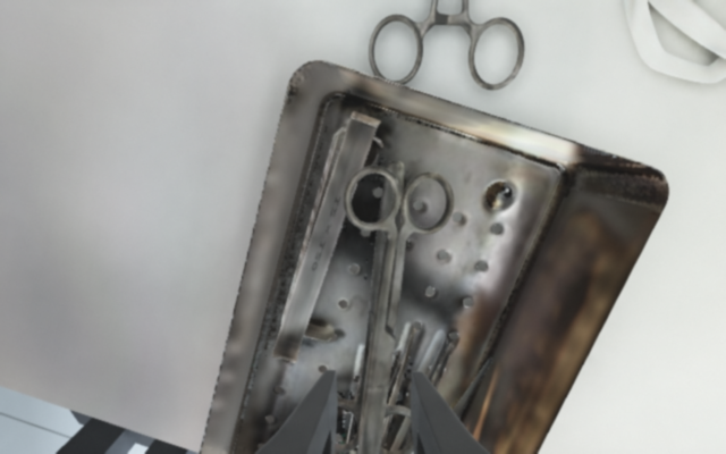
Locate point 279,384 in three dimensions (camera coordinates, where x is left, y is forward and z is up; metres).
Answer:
(0.045, 0.195, -0.086)

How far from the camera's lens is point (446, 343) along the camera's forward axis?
7.07 inches

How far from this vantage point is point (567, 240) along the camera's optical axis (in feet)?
0.496

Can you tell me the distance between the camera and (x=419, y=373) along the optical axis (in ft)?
0.316

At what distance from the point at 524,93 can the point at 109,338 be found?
0.246 meters

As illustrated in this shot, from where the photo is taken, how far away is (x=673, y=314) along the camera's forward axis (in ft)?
0.597

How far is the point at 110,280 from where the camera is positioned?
187 millimetres

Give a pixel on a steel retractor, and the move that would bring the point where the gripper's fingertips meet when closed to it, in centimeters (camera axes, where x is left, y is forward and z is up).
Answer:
(310, 287), offset (2.8, 6.5, 1.8)

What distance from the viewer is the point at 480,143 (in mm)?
162

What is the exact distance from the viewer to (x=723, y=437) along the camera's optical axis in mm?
197

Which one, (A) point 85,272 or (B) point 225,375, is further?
(A) point 85,272

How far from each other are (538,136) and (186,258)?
16.8cm

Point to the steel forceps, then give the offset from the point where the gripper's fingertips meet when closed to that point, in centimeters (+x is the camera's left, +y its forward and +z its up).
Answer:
(453, 20), offset (-3.5, 4.9, 13.3)

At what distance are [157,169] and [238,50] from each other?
6.9 cm

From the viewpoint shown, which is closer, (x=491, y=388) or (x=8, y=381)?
(x=491, y=388)

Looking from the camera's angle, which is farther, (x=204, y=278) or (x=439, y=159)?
(x=204, y=278)

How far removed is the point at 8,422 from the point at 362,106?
165.6 cm

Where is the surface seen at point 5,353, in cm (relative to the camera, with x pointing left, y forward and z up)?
(20.0, 19.9, -7.1)

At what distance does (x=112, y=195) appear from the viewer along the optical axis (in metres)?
0.177

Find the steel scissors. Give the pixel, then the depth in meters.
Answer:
(394, 279), 0.164 meters
